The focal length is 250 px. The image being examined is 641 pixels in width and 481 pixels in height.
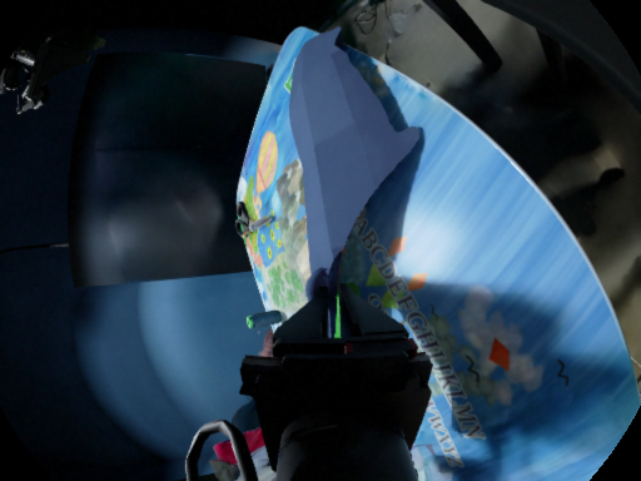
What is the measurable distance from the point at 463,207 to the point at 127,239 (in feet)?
1.99

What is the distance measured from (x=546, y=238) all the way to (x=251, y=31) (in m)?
1.52

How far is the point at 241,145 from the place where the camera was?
591 mm

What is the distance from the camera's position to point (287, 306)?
33.9 centimetres

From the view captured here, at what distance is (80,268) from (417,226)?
64.7 centimetres

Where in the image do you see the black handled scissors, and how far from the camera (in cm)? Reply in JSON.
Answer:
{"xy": [248, 231], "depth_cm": 42.8}

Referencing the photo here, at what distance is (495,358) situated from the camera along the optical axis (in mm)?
109

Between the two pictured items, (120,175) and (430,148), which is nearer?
(430,148)

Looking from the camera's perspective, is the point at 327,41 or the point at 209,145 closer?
the point at 327,41

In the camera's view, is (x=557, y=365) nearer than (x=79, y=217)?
Yes

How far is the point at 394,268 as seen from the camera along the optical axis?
0.17m

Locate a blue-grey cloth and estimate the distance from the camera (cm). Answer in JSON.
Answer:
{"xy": [333, 89], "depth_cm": 17.5}

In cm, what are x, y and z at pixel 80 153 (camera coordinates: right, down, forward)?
(-55.8, -20.3, 36.0)

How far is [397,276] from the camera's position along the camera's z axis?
17.3 centimetres

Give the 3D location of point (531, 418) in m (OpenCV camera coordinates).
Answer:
(0.125, 0.105, 0.081)

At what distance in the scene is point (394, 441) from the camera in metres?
0.07

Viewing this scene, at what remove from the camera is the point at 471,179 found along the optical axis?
0.12 m

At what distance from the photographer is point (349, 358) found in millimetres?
87

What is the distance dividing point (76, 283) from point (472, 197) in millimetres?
695
